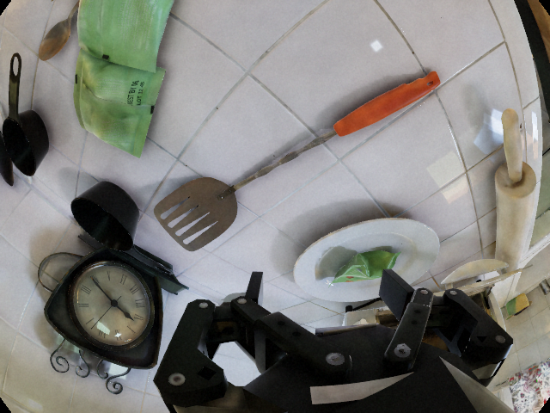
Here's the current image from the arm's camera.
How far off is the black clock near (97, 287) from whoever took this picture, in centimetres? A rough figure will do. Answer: 25 centimetres
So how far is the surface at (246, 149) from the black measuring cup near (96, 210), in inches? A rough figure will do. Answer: 9 inches
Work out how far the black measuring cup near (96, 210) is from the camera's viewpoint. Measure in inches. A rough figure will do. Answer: 10 inches
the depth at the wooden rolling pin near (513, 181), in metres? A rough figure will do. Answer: 0.16 metres
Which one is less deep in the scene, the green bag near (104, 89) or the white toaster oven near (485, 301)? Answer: The green bag
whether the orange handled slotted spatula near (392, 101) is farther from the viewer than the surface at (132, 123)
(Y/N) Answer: N
